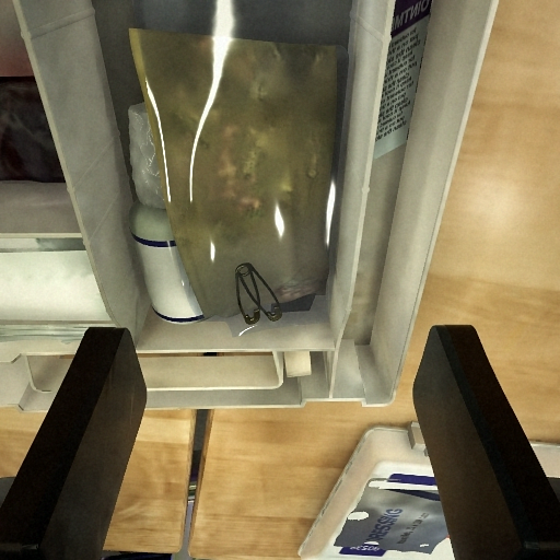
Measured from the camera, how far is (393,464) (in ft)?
0.915

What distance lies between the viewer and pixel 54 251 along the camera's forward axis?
18.7 cm

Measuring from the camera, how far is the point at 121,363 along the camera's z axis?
75 millimetres

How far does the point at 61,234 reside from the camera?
14.4 cm

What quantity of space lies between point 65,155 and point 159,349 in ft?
0.309

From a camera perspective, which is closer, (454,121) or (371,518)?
(454,121)

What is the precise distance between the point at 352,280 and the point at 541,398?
0.687 ft

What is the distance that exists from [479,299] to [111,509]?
212 millimetres

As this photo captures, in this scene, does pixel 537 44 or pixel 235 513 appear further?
pixel 235 513

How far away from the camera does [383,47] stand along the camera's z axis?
112 millimetres

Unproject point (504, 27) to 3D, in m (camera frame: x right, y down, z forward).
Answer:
(0.080, -0.090, 0.158)

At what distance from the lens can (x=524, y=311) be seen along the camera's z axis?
0.241 meters

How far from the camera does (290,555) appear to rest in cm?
41.9

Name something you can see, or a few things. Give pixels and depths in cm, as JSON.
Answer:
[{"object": "grey packet", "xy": [426, 524], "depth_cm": 32.2}, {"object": "plastic packet", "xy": [234, 105], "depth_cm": 13.9}]

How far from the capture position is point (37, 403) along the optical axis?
0.217m

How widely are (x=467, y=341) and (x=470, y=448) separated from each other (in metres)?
0.018

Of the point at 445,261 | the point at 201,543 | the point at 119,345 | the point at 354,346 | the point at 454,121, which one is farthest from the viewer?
the point at 201,543

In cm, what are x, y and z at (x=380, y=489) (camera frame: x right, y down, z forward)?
(6.6, 13.9, 29.5)
